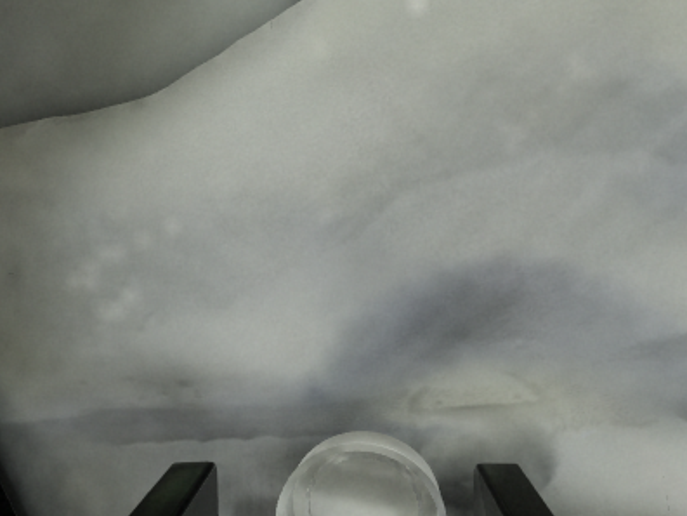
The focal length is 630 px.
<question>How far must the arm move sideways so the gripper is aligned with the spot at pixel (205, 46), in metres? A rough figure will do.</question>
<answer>0.03 m to the left</answer>
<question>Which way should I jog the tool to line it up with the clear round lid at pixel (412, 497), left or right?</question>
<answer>right</answer>
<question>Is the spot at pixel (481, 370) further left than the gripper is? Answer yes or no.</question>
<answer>no</answer>
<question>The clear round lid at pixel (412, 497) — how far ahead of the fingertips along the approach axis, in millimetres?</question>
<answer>around 6 mm</answer>
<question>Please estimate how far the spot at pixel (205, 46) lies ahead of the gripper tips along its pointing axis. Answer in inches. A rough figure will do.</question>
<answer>around 1 in</answer>
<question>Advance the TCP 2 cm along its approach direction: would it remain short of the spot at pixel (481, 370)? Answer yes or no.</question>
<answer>no</answer>
